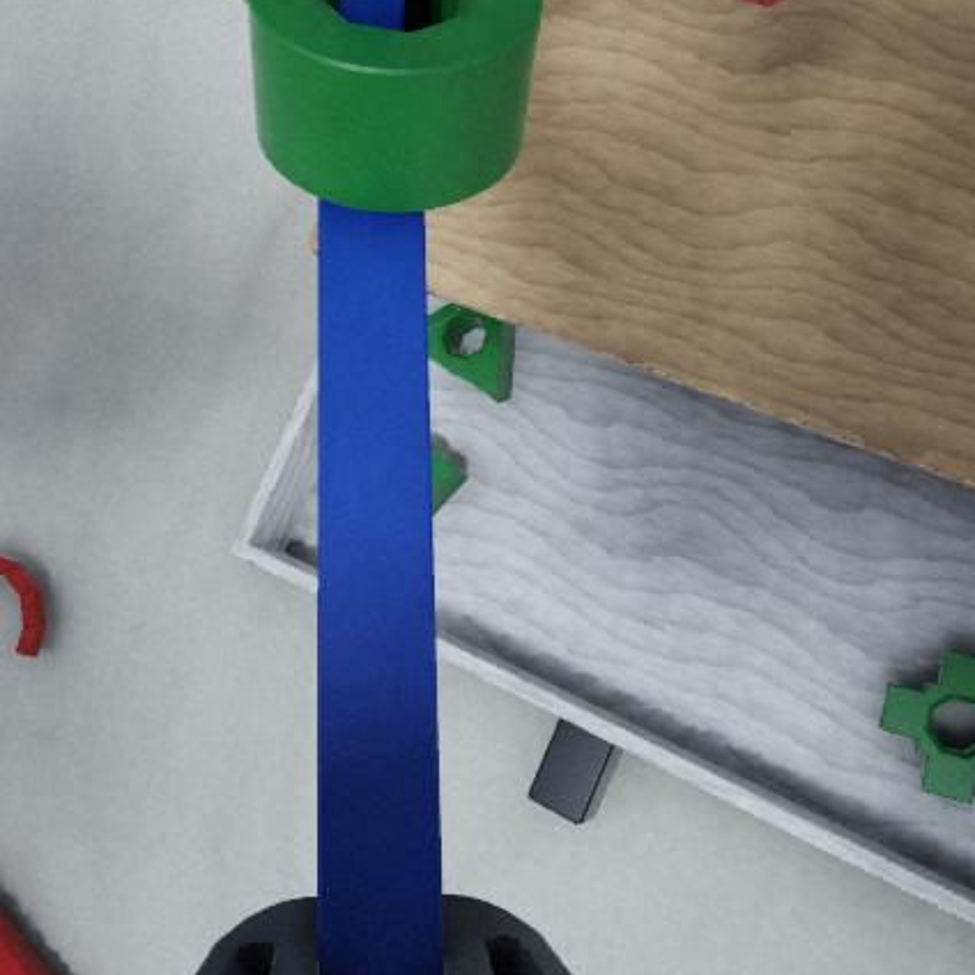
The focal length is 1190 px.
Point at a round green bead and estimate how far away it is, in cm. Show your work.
Pixel: (408, 136)
Endpoints: (251, 62), (535, 62)
Apparent size = 535 - 251 = 284 px
Physical size ~ 2.3 cm
Distance = focal length * physical size / apparent size = 1190 * 2.3 / 284 = 9.6 cm
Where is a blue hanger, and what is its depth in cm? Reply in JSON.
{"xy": [392, 493], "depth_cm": 9.4}
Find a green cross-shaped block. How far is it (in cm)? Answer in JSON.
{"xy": [966, 681], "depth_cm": 25.3}
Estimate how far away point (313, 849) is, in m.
0.324
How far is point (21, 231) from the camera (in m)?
0.415
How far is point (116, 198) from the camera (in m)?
0.402
